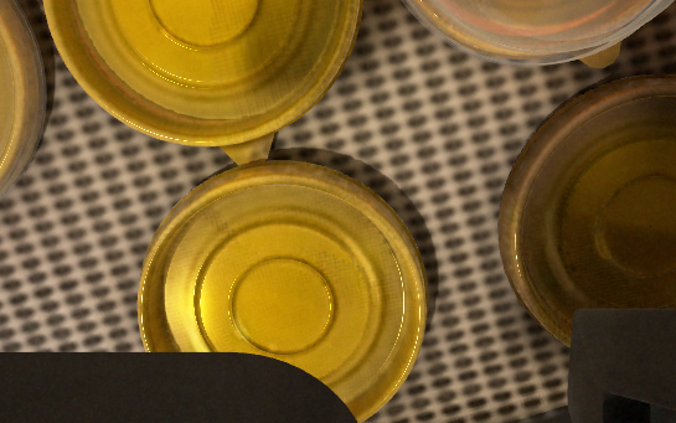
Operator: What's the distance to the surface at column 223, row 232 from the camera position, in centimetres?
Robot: Maybe 19.4 centimetres.
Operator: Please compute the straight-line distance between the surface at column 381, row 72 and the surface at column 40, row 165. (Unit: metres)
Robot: Around 0.082 metres, point to point.
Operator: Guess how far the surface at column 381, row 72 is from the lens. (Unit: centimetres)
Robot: The depth is 18.9 centimetres.
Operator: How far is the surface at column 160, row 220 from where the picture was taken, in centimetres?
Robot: The surface at column 160, row 220 sits about 19.8 centimetres away.
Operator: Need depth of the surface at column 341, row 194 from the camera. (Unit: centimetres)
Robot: It's 18.4 centimetres away.
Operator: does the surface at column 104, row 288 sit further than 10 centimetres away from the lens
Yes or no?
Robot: yes
